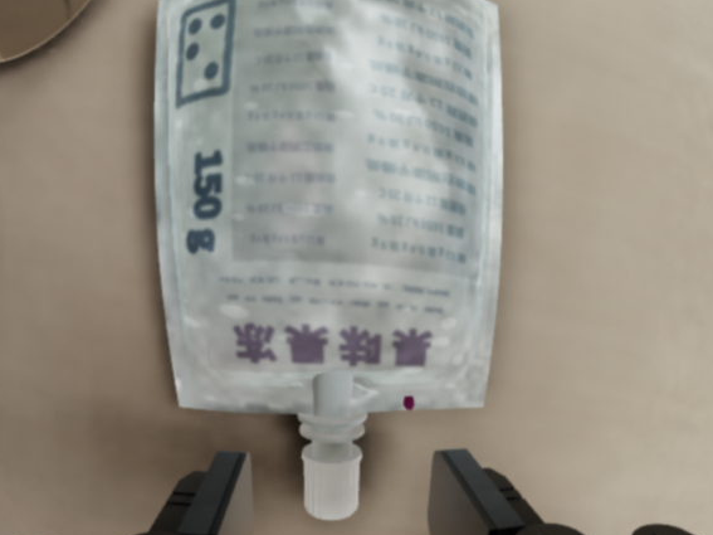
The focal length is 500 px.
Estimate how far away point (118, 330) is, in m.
0.125
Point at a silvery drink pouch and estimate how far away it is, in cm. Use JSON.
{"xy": [366, 83], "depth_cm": 9.1}
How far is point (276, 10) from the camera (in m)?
0.087
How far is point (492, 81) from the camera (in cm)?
10.5
